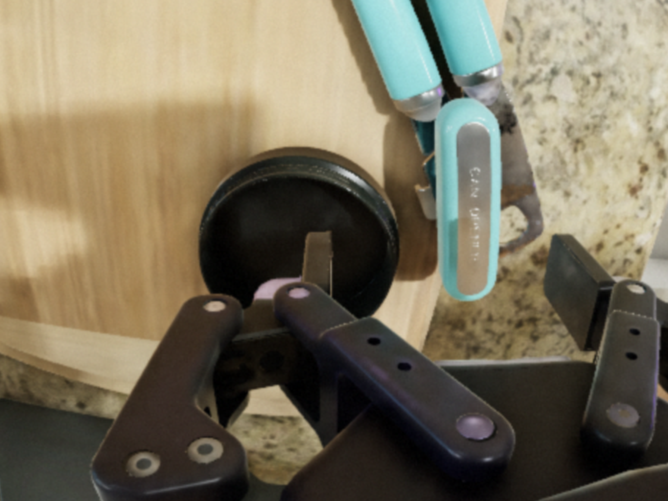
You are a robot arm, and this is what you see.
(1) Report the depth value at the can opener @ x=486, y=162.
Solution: 197 mm
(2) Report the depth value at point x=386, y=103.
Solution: 231 mm
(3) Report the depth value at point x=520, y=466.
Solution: 74 mm
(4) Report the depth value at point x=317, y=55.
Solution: 220 mm
